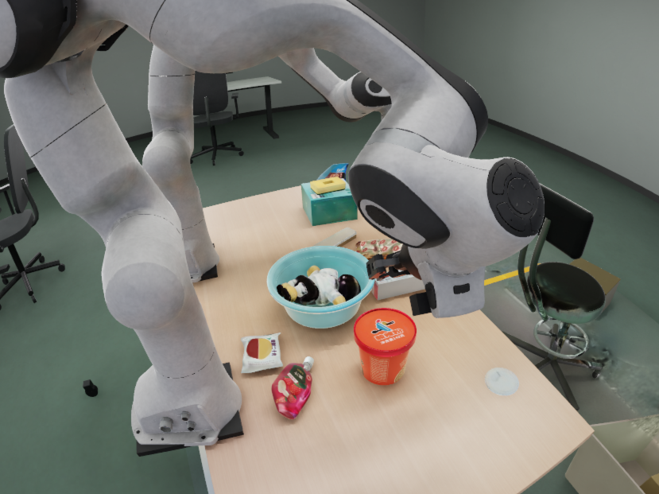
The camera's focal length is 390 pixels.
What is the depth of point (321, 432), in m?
0.63
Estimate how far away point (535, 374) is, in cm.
72.8
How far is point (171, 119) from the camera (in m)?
0.78
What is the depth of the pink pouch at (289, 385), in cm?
71.8
